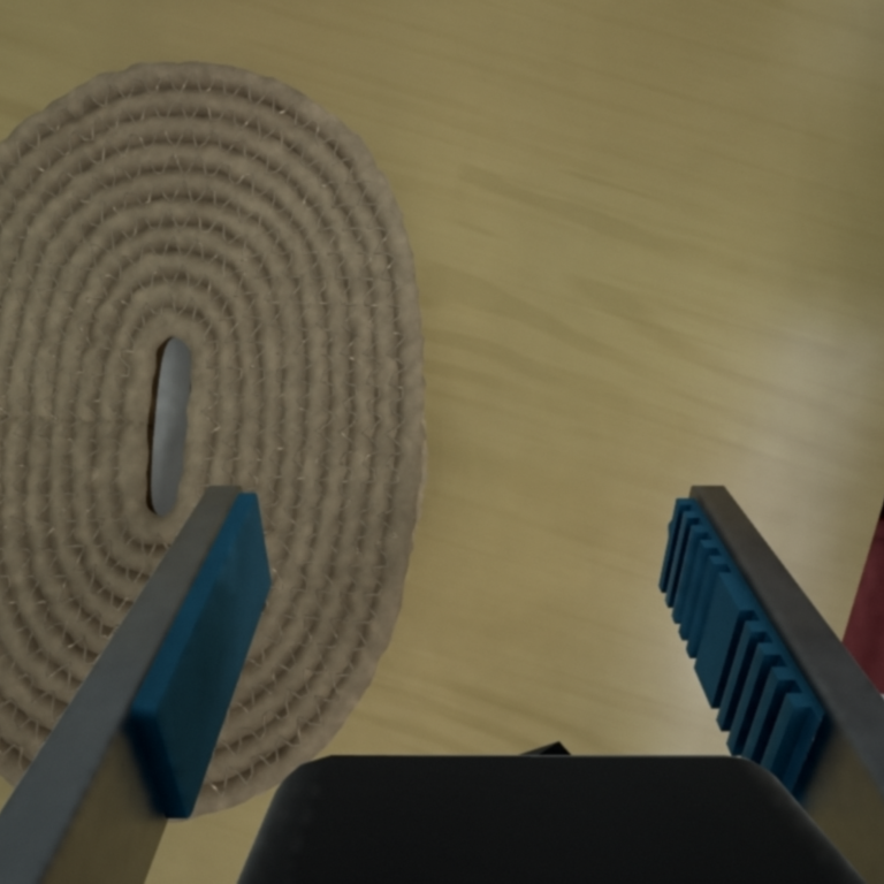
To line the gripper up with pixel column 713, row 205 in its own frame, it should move 4.6 inches right and 1.1 inches up.
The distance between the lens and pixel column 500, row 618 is 11.4 inches.
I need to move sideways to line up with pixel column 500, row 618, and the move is 0.8 inches right.
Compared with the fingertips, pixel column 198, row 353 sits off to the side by 3.1 inches left.
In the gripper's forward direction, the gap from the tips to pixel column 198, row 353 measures 3.5 inches.
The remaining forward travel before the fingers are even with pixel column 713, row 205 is 8.2 inches.
